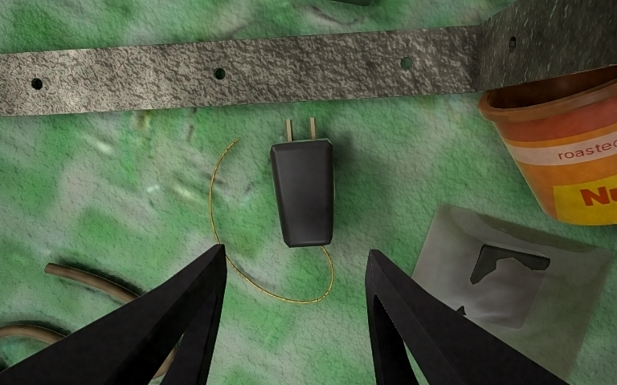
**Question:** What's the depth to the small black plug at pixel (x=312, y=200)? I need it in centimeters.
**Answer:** 14.3 centimeters

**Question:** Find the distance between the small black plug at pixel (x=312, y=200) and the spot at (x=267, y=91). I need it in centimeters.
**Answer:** 5.3 centimeters

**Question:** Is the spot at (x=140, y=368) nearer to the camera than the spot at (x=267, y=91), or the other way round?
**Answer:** the spot at (x=140, y=368)

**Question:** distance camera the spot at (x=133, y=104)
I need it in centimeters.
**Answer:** 16.0 centimeters

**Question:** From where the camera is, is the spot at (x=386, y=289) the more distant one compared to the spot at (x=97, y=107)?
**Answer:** no

